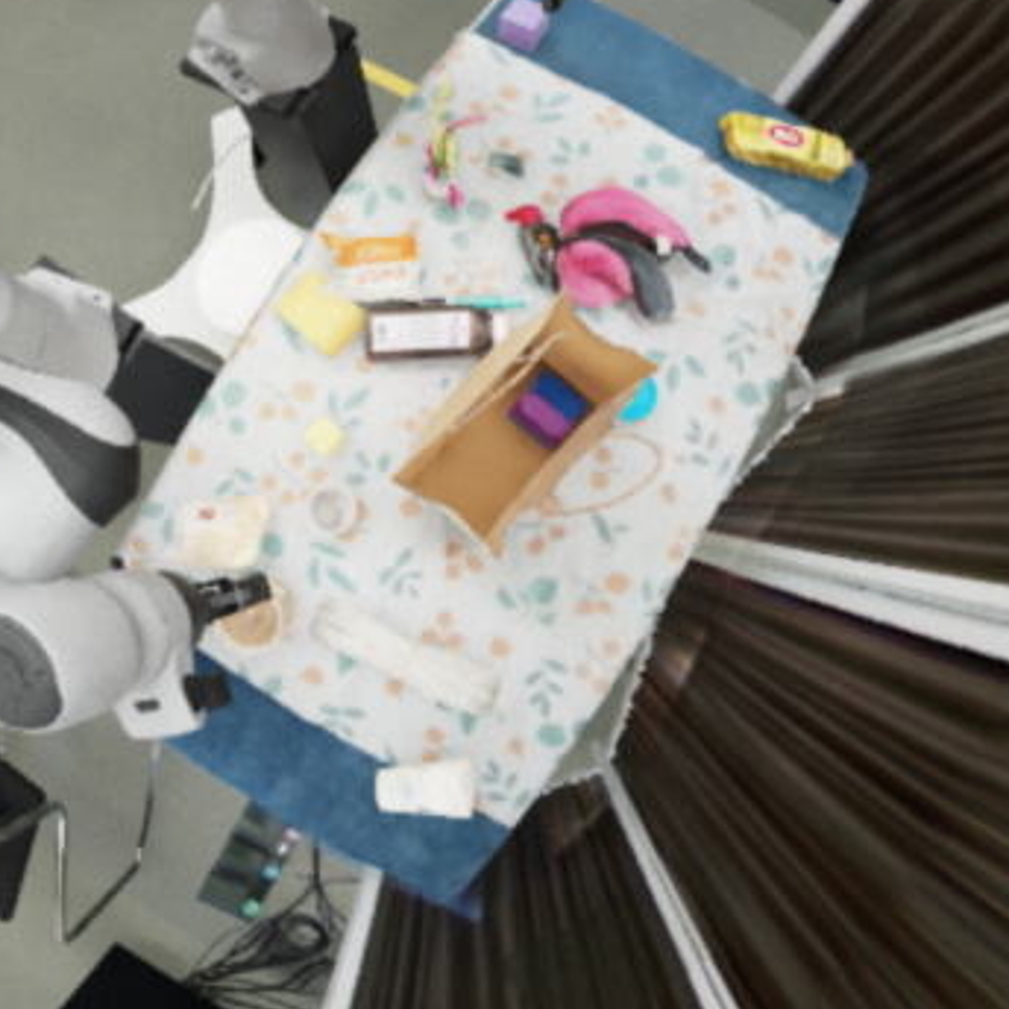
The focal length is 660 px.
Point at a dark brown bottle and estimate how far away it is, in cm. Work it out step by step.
Position in the image: (382, 338)
Opposite edges: (363, 334), (492, 334)
Size in pixels = 492 - 363 = 129 px
Actual size ≈ 14.4 cm
Distance from the camera = focal length · actual size / size in pixels = 660 · 14.4 / 129 = 73.7 cm
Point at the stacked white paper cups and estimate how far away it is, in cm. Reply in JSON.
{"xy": [400, 790], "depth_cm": 66.1}
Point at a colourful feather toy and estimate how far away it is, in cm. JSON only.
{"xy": [450, 156], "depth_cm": 74.2}
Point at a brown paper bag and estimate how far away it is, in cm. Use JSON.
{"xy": [505, 467], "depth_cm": 75.4}
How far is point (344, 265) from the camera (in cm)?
73.1
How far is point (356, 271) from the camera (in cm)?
73.9
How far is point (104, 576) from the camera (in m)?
0.397
